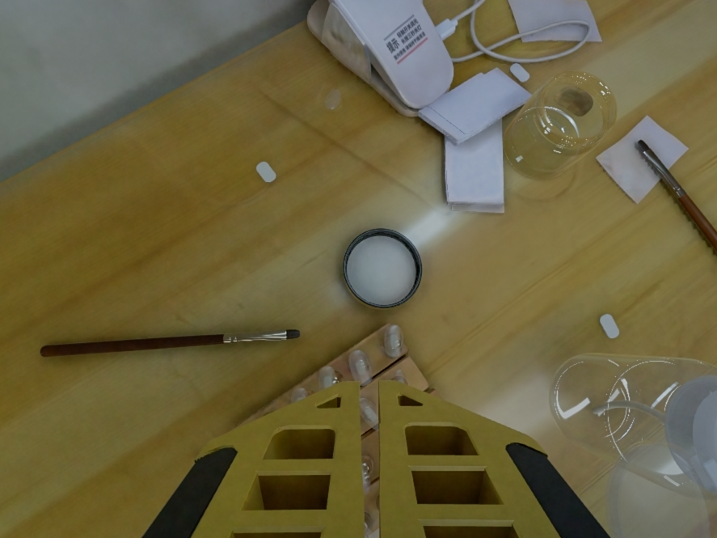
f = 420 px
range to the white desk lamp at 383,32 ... 10.0 inches
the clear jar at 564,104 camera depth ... 10.8 inches
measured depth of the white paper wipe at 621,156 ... 11.3 inches
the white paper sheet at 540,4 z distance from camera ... 12.0 inches
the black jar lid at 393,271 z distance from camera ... 10.6 inches
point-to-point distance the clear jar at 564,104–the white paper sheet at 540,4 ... 3.7 inches
